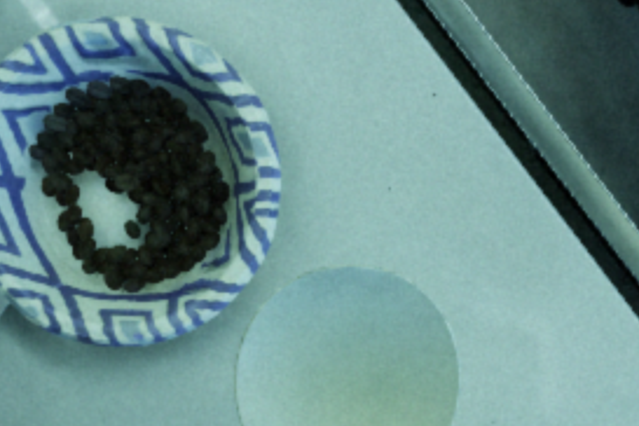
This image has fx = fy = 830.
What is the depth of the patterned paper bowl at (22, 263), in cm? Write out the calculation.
Real span ~ 15.0 cm
Opposite edges: (118, 16), (118, 345)
Apparent span = 345 - 16 = 329 px
Depth = focal length * real span / apparent span = 830 * 15.0 / 329 = 37.8 cm
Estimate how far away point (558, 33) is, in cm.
124.7
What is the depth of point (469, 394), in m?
0.42
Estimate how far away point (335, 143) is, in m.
0.41
